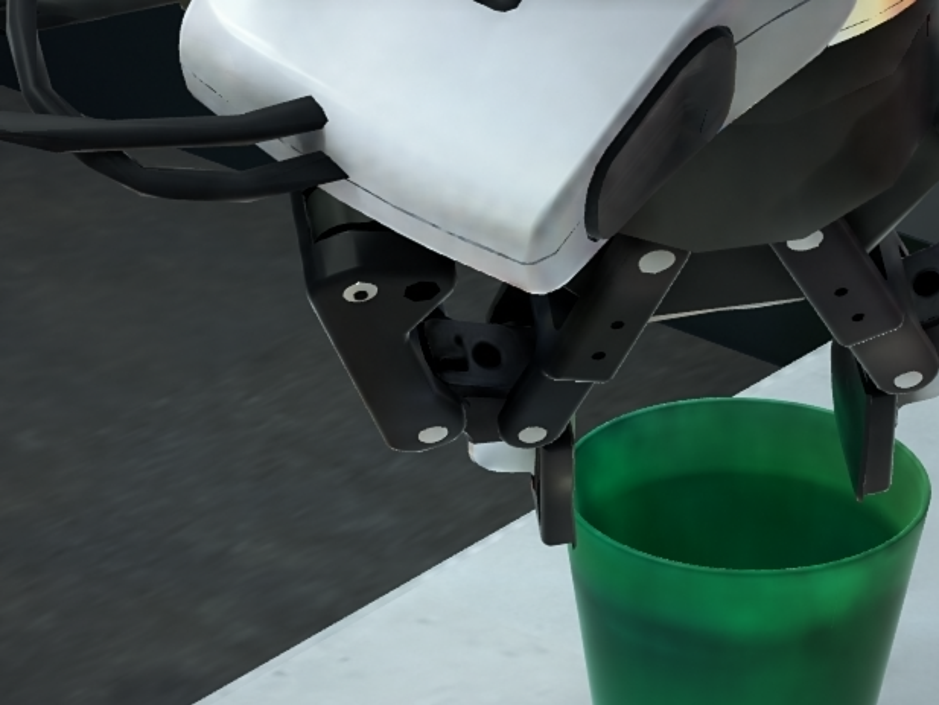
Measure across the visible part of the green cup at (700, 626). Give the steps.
True size: about 6.7 cm
Edge pixels: (578, 615), (893, 644)
Size in pixels = sqrt((893 - 578)^2 + (644 - 615)^2) = 316 px
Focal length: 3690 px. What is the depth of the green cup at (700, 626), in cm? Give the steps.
Distance = focal length * true size / size in pixels = 3690 * 6.7 / 316 = 78.2 cm
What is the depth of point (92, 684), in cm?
251.5
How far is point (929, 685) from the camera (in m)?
0.862
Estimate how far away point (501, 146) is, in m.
0.488
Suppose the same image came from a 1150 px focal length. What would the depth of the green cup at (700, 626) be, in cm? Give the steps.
Distance = focal length * true size / size in pixels = 1150 * 6.7 / 316 = 24.4 cm
